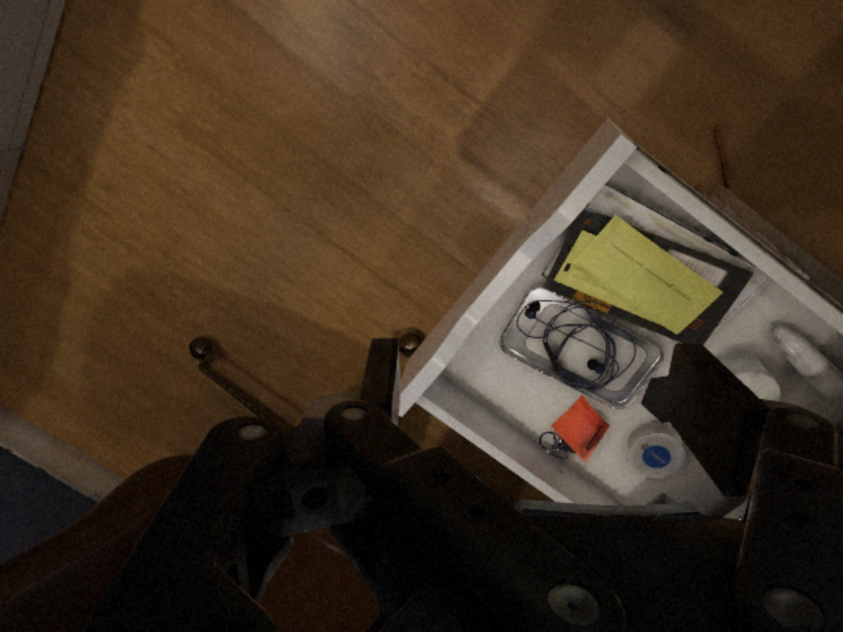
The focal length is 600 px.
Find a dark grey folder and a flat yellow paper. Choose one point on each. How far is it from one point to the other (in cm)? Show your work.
Dark grey folder: at (586, 221), depth ≈ 55.4 cm
Flat yellow paper: at (611, 250), depth ≈ 55.0 cm
Gap across the image ≈ 3.5 cm
Depth gap = 55.4 - 55.0 = 0.4 cm
Distance = √(gap across the image² + depth gap²) = √(3.5² + 0.4²) = 3.5 cm
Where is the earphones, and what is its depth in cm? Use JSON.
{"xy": [601, 366], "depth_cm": 61.3}
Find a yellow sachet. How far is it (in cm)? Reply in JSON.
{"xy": [567, 275], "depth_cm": 57.5}
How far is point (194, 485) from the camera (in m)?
0.094
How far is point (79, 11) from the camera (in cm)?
118.1
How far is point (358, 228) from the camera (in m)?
1.263
